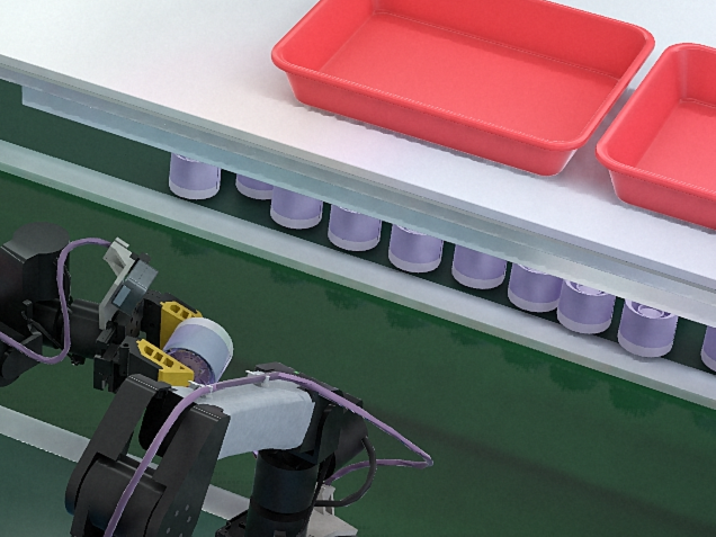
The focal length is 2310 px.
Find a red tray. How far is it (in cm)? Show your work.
Position in the image: (509, 66)
Edge pixels: (300, 20), (612, 106)
Apparent size = √((612 - 300)² + (106 - 20)²) = 324 px
Physical size ≈ 31.1 cm
Distance = focal length × physical size / apparent size = 2310 × 31.1 / 324 = 221.7 cm
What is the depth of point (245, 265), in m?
2.79
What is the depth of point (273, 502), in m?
2.08
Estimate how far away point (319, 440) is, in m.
2.04
